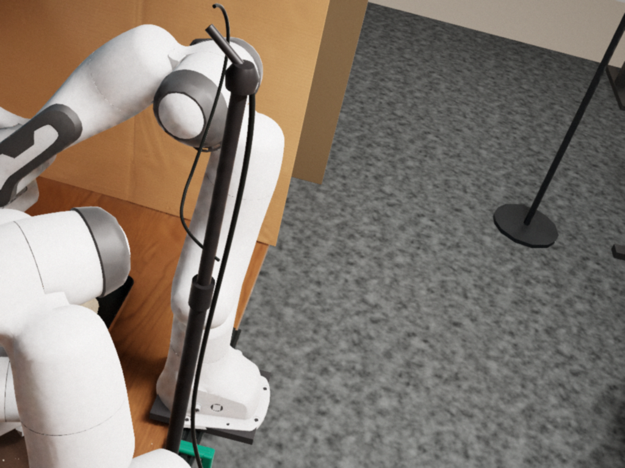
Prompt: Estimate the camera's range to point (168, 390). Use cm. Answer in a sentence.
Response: Relative to the camera, point (168, 390) sits at a depth of 141cm.

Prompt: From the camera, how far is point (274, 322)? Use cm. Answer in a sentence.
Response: In this image, the depth of point (274, 322) is roughly 276cm.

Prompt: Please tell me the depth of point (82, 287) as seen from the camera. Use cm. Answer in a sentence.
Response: The distance from the camera to point (82, 287) is 78cm.

